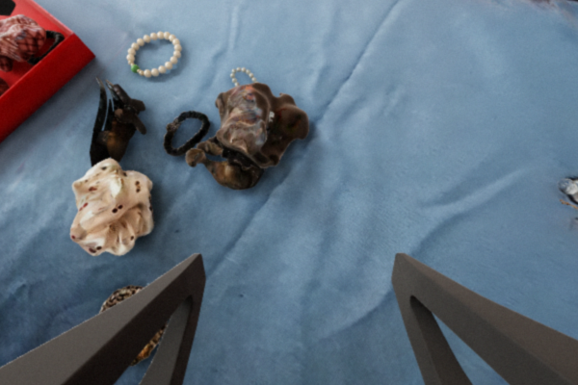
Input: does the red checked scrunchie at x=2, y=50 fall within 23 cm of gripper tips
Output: Nope.
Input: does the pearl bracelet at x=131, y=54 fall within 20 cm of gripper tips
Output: Nope.
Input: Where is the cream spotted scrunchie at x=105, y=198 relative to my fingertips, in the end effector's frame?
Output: 15.5 cm to the left, 3.5 cm down and 11.0 cm forward.
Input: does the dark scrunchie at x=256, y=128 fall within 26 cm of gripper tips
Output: Yep.
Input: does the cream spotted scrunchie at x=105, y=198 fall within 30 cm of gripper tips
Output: Yep.
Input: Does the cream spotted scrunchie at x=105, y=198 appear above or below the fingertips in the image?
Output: Above.
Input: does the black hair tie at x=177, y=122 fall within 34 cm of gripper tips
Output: Yep.
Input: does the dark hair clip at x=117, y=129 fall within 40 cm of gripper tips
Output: Yep.
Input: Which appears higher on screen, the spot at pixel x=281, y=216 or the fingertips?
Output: The spot at pixel x=281, y=216.
